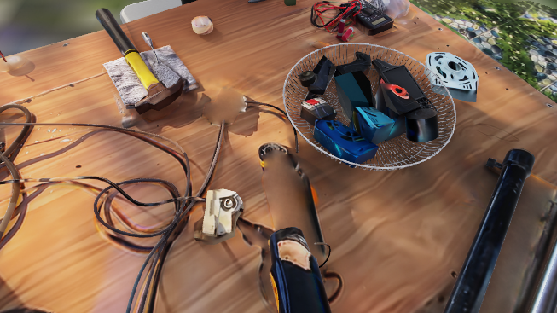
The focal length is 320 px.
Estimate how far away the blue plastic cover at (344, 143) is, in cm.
60.6
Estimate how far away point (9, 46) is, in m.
1.457
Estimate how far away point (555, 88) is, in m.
1.560
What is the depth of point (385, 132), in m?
0.612
